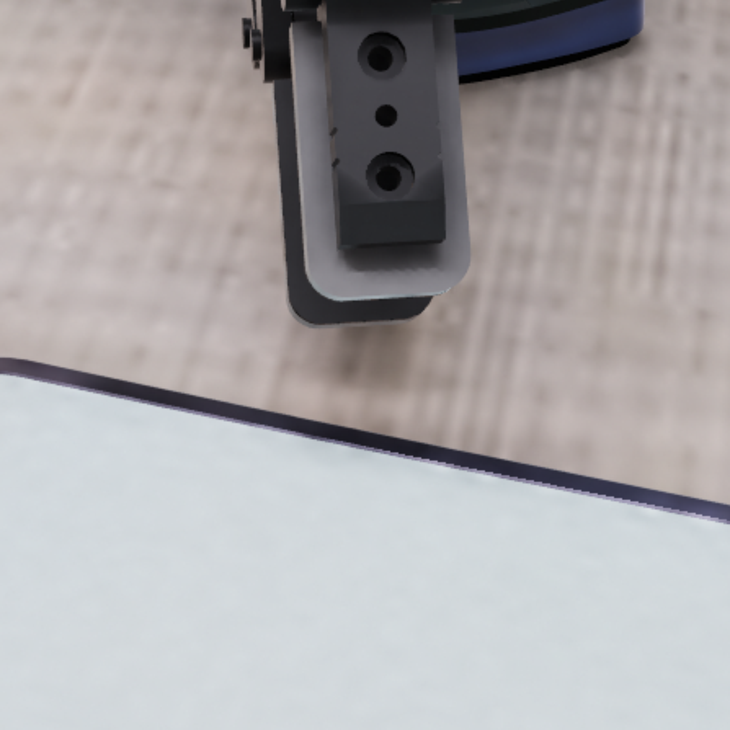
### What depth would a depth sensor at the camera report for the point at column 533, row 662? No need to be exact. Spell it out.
Thirty-one centimetres

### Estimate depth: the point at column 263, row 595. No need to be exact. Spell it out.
Thirty-two centimetres

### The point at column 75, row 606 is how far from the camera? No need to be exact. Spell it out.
Thirty-one centimetres

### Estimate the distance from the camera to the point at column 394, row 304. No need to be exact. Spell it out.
Thirty-five centimetres

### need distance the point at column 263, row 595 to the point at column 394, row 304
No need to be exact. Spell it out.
Five centimetres

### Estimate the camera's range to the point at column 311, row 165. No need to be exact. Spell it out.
Thirty-one centimetres

